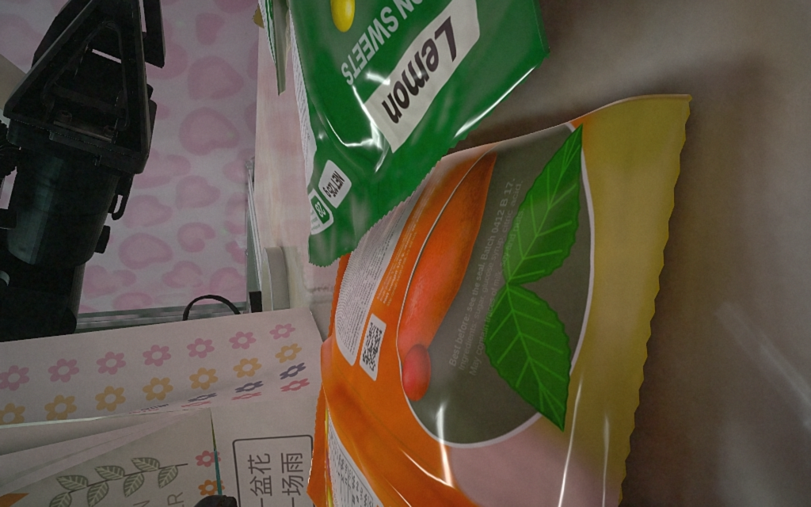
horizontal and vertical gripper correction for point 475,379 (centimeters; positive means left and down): -1, -2
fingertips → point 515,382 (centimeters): 3
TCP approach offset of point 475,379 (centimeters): 1
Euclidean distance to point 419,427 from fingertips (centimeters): 2
